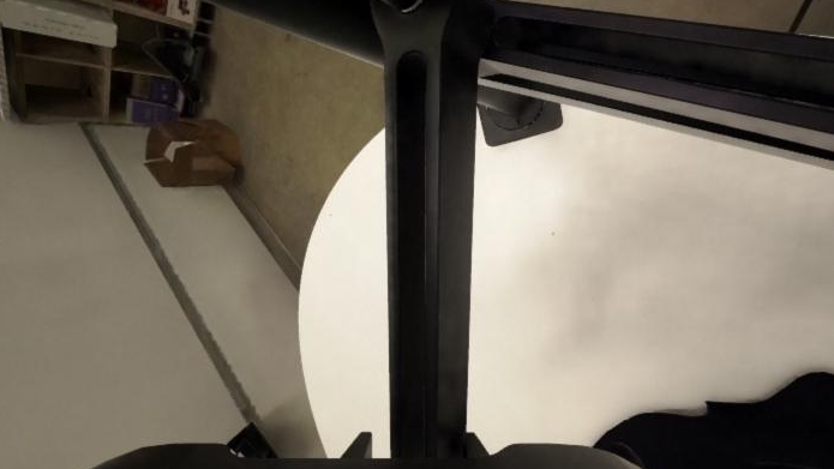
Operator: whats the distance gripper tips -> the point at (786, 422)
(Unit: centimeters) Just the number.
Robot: 28.8
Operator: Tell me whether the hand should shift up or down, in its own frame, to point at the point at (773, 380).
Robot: down
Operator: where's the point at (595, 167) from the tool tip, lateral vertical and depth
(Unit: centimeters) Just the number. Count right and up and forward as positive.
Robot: (15.7, 11.2, 16.5)
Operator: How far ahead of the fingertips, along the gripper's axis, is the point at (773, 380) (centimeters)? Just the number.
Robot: 11.8
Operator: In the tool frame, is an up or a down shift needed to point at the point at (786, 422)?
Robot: down
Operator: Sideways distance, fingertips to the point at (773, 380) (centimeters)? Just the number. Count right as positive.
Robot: 27.0
